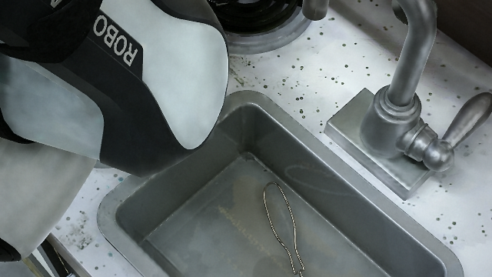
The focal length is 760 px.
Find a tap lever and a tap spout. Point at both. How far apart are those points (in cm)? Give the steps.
Tap lever: pixel (433, 150), depth ~ 58.8 cm
Tap spout: pixel (410, 56), depth ~ 52.9 cm
Offset in the image plane ~ 7.3 cm
Depth offset = 58.8 - 52.9 = 5.9 cm
Total distance = sqrt(offset in the image plane**2 + depth offset**2) = sqrt(7.3**2 + 5.9**2) = 9.4 cm
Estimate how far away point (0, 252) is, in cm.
42.3
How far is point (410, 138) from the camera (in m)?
0.593
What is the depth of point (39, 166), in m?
0.429
